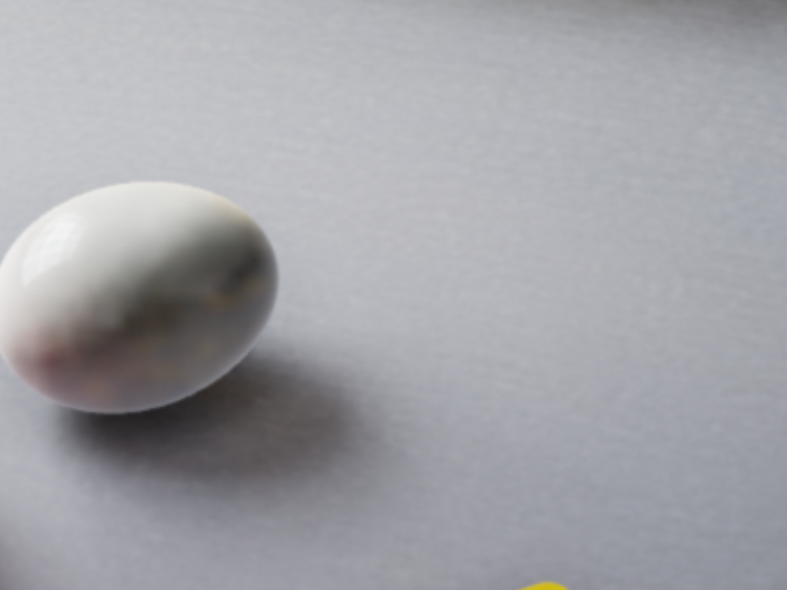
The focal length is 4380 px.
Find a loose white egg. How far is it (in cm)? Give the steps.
Pixel: (139, 256)
Opposite edges: (134, 181), (134, 411)
Size in the image = 411 − 181 = 230 px
Real size ≈ 4.1 cm
Distance = focal length × real size / size in the image = 4380 × 4.1 / 230 = 78.1 cm
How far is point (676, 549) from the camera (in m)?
0.759
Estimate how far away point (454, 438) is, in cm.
78.8
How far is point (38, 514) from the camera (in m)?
0.772
